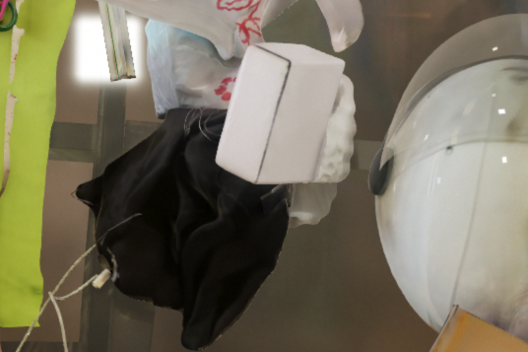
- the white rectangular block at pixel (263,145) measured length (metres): 0.14
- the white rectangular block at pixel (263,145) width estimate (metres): 0.10
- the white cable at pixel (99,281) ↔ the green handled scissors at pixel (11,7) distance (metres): 0.29
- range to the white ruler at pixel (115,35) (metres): 1.66
